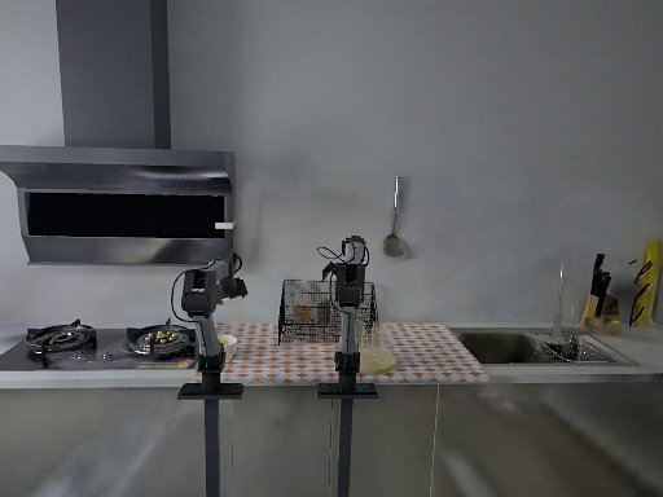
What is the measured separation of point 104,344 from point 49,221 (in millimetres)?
593

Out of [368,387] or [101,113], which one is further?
[101,113]

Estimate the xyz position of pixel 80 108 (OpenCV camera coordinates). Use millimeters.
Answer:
(-962, -539, 1882)

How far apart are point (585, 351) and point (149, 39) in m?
2.272

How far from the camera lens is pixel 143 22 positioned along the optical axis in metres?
1.847

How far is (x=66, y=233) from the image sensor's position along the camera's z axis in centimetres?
213.2

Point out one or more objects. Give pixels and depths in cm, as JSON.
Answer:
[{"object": "range hood", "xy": [100, 206], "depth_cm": 211.8}, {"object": "yellow rectangular panel", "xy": [650, 291], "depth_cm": 235.7}, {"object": "knife block", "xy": [597, 309], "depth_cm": 234.5}, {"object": "black wire rack", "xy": [281, 329], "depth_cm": 207.4}, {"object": "stove burner", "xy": [77, 328], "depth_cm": 212.4}, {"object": "gas hob", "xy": [105, 338], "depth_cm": 208.2}]

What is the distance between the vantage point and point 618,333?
234.8 centimetres

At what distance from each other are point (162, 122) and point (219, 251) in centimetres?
60.4

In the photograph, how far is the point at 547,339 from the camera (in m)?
2.363

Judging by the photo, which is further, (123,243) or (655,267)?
(655,267)

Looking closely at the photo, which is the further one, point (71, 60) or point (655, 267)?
point (655, 267)

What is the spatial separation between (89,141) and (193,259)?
650 millimetres

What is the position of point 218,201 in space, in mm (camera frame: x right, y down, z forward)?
(-497, -207, 2152)

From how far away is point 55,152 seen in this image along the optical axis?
183.6 cm

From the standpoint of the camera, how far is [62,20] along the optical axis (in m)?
1.823

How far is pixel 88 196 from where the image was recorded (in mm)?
2102

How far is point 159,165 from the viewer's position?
1.875m
